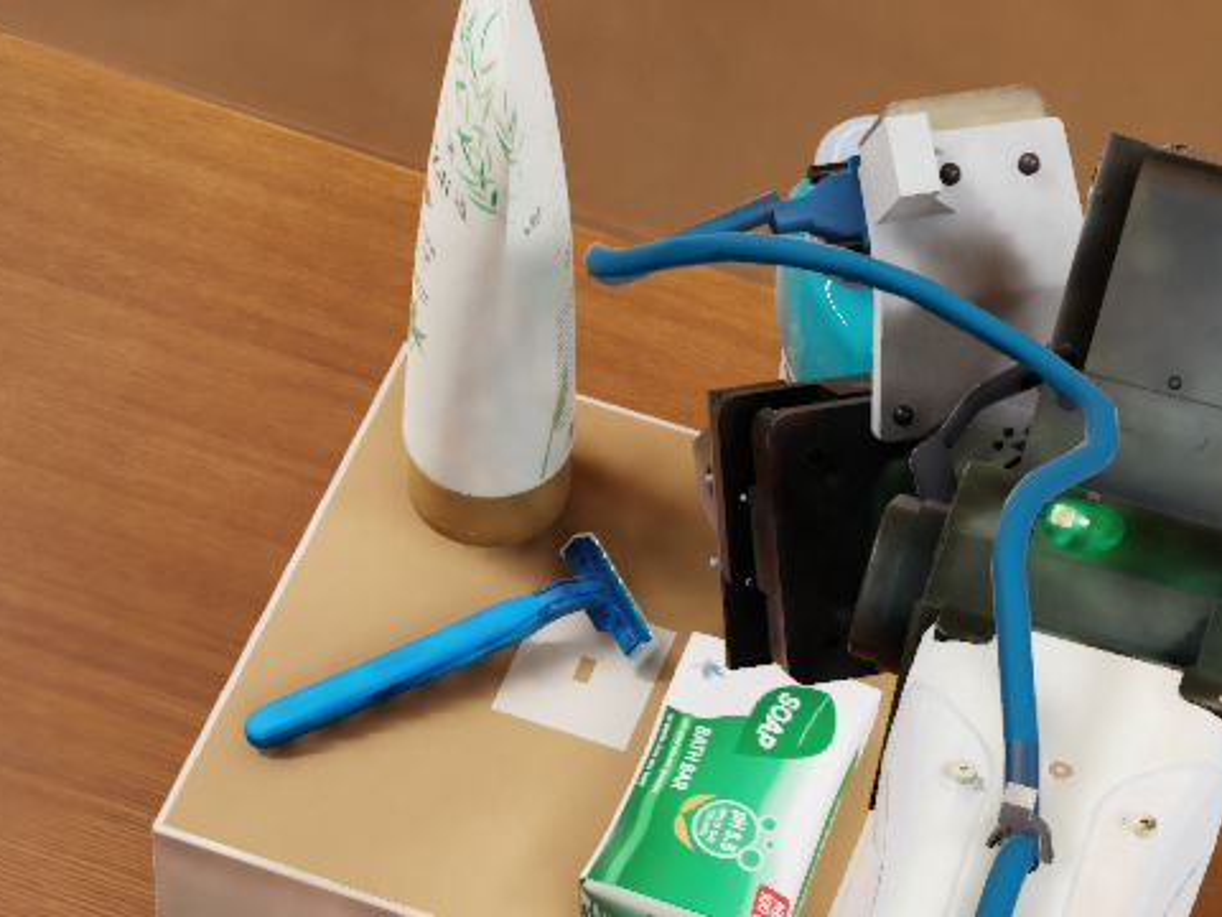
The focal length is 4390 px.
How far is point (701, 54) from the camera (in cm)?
137.1
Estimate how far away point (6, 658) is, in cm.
133.7
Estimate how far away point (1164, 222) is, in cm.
90.4
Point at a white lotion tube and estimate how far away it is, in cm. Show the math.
Pixel: (512, 263)
Endpoints: (418, 248), (572, 248)
Span in pixels = 572 - 418 = 154 px
Physical span ≈ 4.1 cm
Distance = focal length · physical span / span in pixels = 4390 · 4.1 / 154 = 116.9 cm
